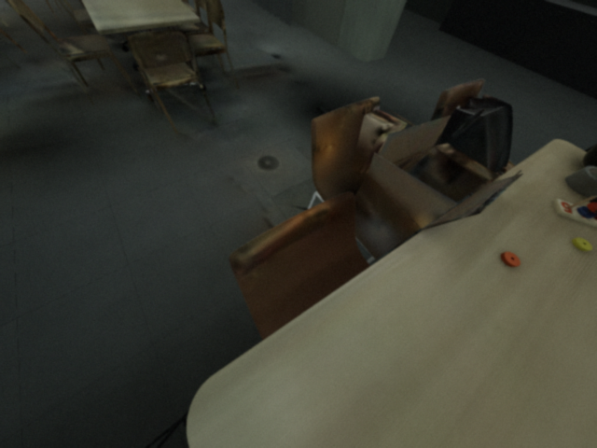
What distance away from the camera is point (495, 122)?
2.996ft

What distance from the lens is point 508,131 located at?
0.975 meters

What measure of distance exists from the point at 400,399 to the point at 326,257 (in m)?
0.379

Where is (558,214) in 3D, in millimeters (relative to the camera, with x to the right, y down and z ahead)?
(775, -29, 538)

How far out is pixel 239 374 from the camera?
0.294 m

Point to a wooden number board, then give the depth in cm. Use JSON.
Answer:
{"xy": [573, 212], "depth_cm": 52.9}

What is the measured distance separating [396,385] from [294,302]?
1.099 feet

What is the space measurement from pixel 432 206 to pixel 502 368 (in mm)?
321

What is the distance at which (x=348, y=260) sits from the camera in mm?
662

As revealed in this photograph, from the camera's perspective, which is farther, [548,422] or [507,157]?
[507,157]

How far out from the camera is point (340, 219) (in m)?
0.543

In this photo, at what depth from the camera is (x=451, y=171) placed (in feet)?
2.094

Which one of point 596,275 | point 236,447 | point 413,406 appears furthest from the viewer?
point 596,275

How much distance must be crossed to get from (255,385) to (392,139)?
1.985 ft

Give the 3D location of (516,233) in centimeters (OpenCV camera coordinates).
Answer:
(58.8, 2.6, 48.7)

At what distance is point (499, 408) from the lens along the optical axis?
30.4 centimetres

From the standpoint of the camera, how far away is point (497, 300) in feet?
1.291

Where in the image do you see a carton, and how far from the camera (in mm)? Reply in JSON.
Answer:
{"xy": [445, 182], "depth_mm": 672}

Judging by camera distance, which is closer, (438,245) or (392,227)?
(438,245)
